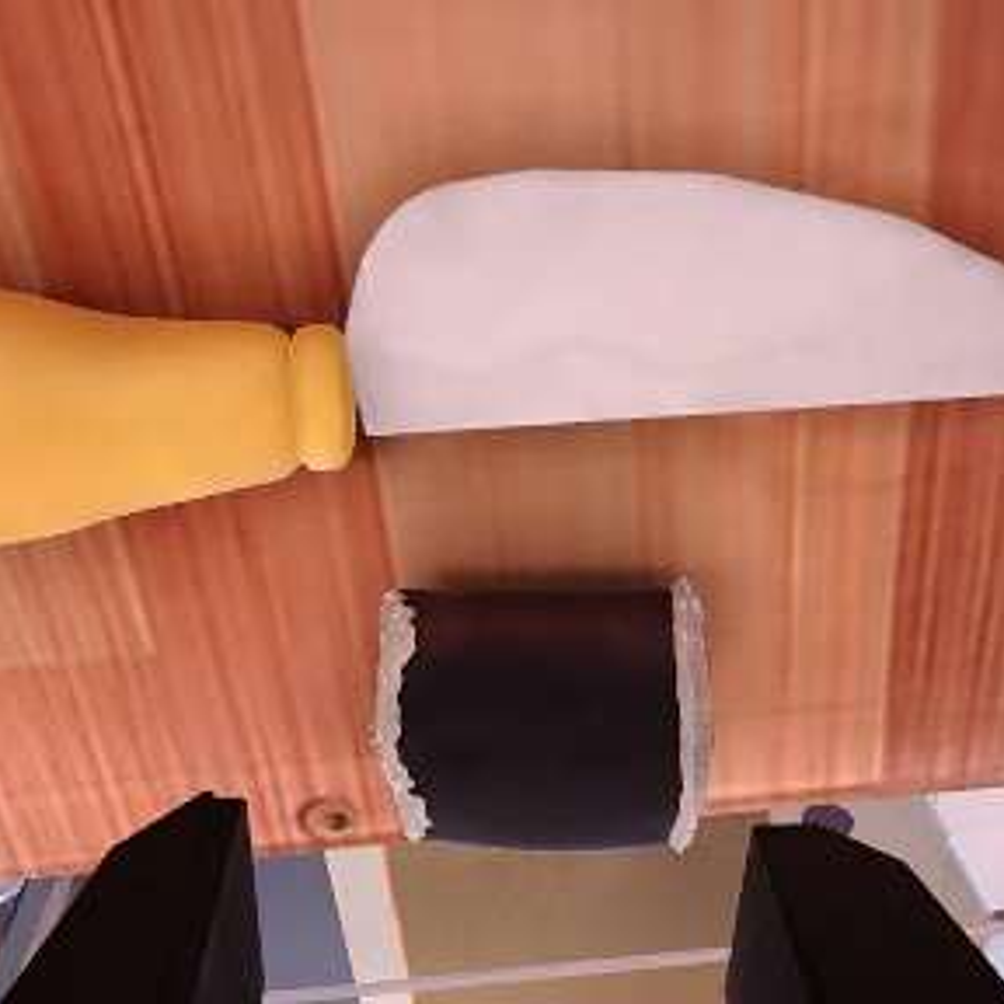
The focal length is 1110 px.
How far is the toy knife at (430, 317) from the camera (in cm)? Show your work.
True size ≈ 2.4 cm
Edge pixels: (412, 195), (447, 431)
Size in pixels = √((447 − 412)² + (431 − 195)²) = 239 px
Distance = focal length × true size / size in pixels = 1110 × 2.4 / 239 = 11.1 cm
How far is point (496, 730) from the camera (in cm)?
11.1
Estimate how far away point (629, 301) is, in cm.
11.1
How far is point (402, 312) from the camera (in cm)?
10.9
